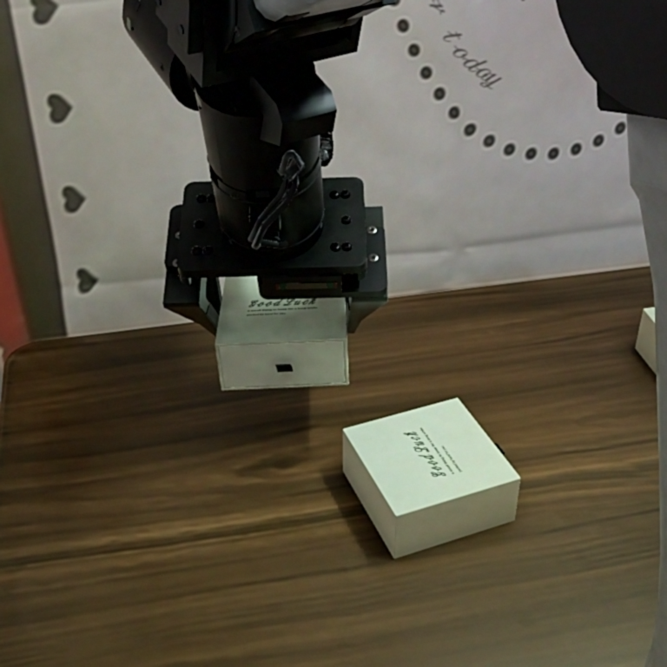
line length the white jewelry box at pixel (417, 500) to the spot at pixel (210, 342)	24.3 cm
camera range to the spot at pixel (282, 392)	67.5 cm
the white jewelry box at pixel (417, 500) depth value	54.2 cm
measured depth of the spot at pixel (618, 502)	58.7 cm
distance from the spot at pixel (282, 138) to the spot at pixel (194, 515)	25.3 cm
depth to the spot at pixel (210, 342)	72.3 cm
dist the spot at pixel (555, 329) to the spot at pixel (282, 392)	21.3 cm
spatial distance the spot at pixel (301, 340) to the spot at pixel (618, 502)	21.3 cm
